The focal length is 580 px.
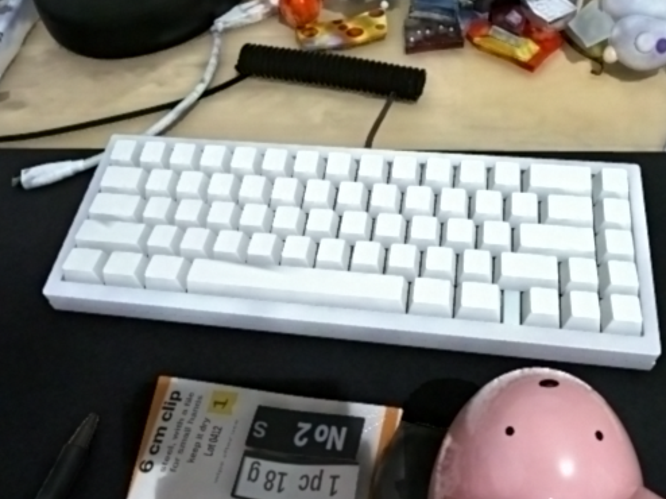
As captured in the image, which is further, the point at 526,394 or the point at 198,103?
the point at 198,103

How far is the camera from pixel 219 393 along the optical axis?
11.39 inches

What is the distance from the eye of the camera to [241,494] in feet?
0.833

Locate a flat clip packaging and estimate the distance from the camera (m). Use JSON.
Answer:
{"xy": [363, 478], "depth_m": 0.251}

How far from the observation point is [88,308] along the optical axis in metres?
0.327

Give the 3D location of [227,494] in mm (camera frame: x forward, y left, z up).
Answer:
(257, 47, -109)

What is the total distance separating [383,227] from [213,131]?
0.182 metres

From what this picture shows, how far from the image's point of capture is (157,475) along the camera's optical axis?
26.7 centimetres

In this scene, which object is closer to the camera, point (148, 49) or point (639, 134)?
point (639, 134)

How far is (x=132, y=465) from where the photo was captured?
0.276m

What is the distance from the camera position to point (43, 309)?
1.115ft

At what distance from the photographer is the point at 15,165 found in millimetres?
423

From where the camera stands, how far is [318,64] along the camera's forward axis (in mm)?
439

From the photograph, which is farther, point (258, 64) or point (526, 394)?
point (258, 64)

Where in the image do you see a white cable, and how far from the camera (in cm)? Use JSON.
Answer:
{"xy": [57, 173], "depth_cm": 40.2}

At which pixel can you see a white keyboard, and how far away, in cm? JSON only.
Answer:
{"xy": [376, 212], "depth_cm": 32.3}

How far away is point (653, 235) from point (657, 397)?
10.5 cm

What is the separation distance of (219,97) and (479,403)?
1.144ft

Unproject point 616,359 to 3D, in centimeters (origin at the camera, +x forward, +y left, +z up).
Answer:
(27.2, -13.9, -5.4)

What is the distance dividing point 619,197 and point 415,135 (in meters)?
0.151
